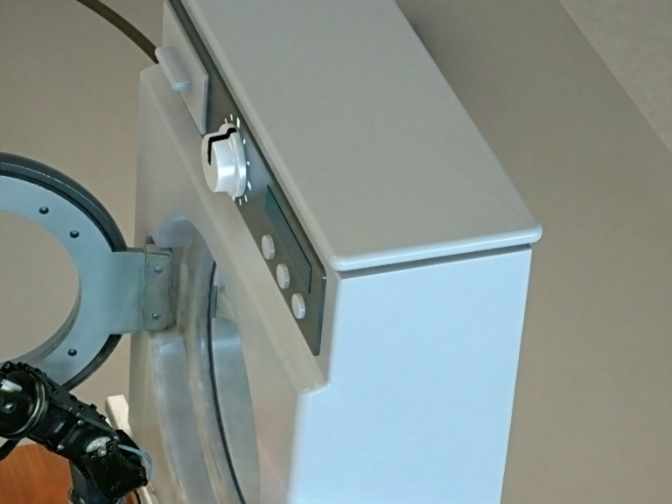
The distance from the washing machine soap drawer at 185,58 to the washing machine dial at 216,170 is 0.13 meters.
The distance from point 325,99 to point 260,223 is 0.09 meters.
The distance from point 194,449 to point 178,377 is 0.06 meters.
The distance from point 490,347 to point 434,453 is 0.09 meters.
